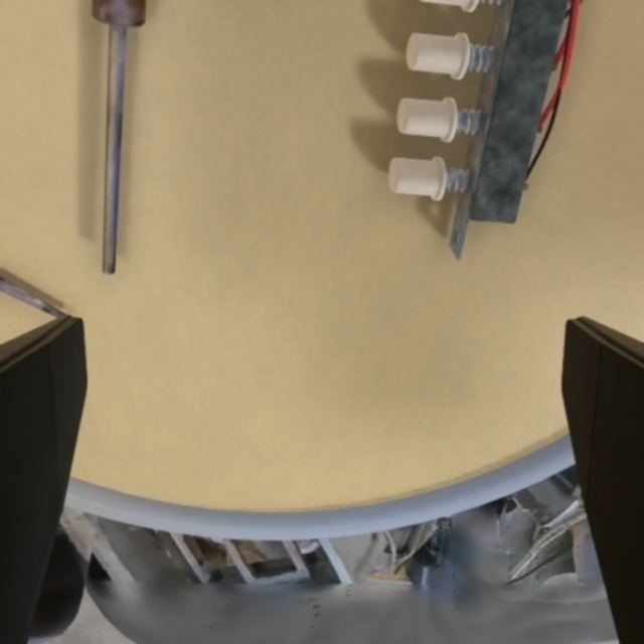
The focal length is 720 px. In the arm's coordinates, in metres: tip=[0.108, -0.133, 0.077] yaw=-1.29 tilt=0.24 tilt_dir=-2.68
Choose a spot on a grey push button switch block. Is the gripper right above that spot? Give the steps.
Grey push button switch block: at (500, 131)
Spot straight below the gripper: (305, 166)
Error right in the image ≈ 0.057 m
Error up in the image ≈ 0.014 m
Image right, in the arm's axes = (cos(yaw), sin(yaw)) = (cos(-1.29), sin(-1.29)) = (0.277, -0.961)
Image up, in the arm's axes = (-sin(yaw), cos(yaw)) = (0.961, 0.277)
Move = error right * image right + error up * image up = 0.057 * (0.277, -0.961) + 0.014 * (0.961, 0.277) = (0.029, -0.051) m
Goal = tip + move = (0.108, -0.133) + (0.029, -0.051) = (0.137, -0.184) m
Distance to move = sqrt(0.029^2 + (-0.051)^2) = 0.059 m
Lined up (within 0.02 m)? 0.059 >= 0.02, so no
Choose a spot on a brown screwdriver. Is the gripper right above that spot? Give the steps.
Brown screwdriver: at (129, 17)
Spot straight below the gripper: (305, 166)
Error right in the image ≈ -0.046 m
Error up in the image ≈ 0.045 m
Image right, in the arm's axes = (cos(yaw), sin(yaw)) = (cos(-1.29), sin(-1.29)) = (0.277, -0.961)
Image up, in the arm's axes = (-sin(yaw), cos(yaw)) = (0.961, 0.277)
Move = error right * image right + error up * image up = -0.046 * (0.277, -0.961) + 0.045 * (0.961, 0.277) = (0.031, 0.057) m
Goal = tip + move = (0.108, -0.133) + (0.031, 0.057) = (0.139, -0.076) m
Distance to move = sqrt(0.031^2 + 0.057^2) = 0.065 m
Lined up (within 0.02 m)? 0.065 >= 0.02, so no
